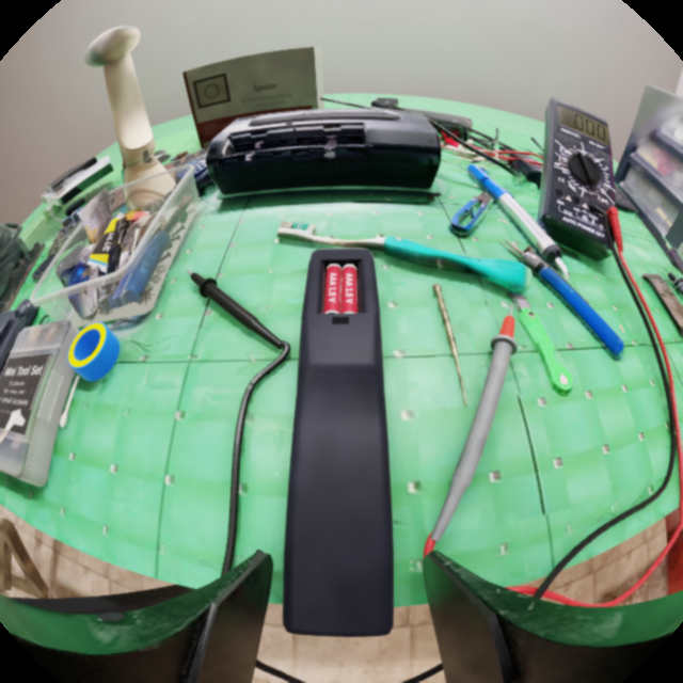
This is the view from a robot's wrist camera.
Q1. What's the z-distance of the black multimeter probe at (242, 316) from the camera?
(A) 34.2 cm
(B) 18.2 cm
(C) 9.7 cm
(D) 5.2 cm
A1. B

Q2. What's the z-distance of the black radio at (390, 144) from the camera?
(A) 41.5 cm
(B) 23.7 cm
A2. B

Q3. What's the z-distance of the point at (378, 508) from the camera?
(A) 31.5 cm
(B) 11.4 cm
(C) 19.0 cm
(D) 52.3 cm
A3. B

